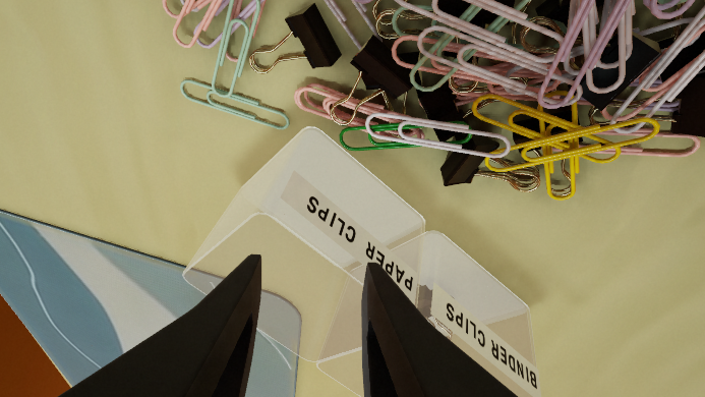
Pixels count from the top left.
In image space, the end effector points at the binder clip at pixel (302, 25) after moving up.
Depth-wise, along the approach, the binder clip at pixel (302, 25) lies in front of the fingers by 6.5 centimetres.
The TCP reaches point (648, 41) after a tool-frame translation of 8.9 centimetres to the right, 5.5 centimetres up and 3.2 centimetres forward.
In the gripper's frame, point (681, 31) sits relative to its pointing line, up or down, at 5.6 centimetres up.
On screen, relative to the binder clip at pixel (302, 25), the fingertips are lower.
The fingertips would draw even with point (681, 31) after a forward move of 4.0 centimetres.
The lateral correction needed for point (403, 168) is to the right.
